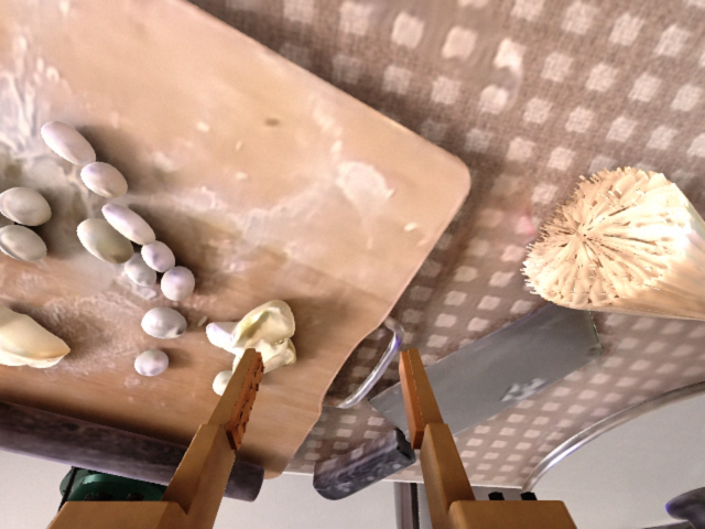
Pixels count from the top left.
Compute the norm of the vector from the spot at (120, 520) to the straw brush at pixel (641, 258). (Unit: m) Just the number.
0.202
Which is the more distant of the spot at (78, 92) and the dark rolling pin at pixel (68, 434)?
dark rolling pin at pixel (68, 434)
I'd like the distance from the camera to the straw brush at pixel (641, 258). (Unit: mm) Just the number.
128
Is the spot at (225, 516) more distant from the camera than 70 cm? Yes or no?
yes
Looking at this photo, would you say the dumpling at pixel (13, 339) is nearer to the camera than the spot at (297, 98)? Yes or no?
no
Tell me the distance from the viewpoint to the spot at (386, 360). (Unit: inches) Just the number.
8.0
